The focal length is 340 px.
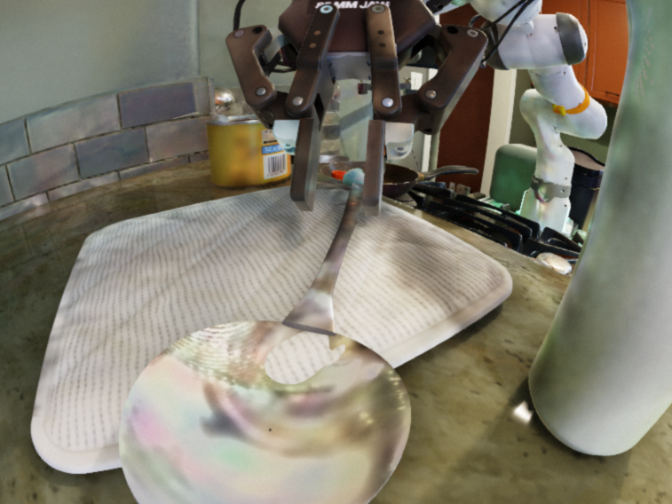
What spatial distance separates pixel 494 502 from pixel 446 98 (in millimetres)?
146

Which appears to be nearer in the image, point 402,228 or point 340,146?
point 402,228

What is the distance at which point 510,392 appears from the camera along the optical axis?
0.100 meters

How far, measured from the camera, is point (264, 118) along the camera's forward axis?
15.5cm

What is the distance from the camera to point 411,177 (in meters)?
0.685

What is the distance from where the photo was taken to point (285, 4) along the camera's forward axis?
859 millimetres

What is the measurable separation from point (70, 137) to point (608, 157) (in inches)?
18.36

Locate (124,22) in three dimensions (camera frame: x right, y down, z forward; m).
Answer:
(-0.258, -0.289, 0.291)

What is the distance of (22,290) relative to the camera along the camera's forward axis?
143 mm

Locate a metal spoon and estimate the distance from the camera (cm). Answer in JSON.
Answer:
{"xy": [234, 476], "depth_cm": 5.6}

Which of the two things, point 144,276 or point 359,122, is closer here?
point 144,276

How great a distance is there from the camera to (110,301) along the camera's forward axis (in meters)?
0.127

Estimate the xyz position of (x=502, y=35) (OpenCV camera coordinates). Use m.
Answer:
(0.216, -0.288, 0.343)

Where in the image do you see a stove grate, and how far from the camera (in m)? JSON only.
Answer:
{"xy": [531, 245], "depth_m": 0.493}

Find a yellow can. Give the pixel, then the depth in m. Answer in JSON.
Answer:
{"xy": [251, 155], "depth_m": 0.289}

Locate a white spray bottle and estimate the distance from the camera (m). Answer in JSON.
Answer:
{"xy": [638, 263], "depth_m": 0.053}

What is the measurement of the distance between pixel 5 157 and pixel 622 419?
0.527m

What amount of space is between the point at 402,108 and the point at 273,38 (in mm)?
84

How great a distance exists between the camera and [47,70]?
0.833ft

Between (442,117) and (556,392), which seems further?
(442,117)

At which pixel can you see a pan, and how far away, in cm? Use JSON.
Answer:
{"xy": [393, 188], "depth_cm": 58.6}

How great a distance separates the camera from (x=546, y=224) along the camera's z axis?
800 millimetres
